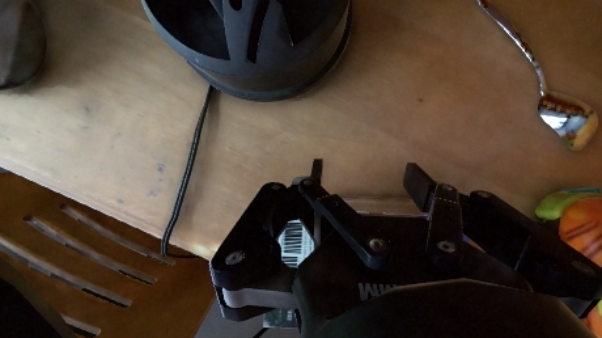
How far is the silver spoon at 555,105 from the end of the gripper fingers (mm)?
200
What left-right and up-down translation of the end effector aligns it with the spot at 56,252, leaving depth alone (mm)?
405 left / 154 down
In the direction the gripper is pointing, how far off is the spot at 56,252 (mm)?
62
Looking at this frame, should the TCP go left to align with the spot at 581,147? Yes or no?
no
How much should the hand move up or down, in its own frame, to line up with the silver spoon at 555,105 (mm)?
47 up
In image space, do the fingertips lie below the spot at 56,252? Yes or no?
no
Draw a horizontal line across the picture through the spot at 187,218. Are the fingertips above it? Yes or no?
yes
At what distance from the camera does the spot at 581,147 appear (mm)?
201
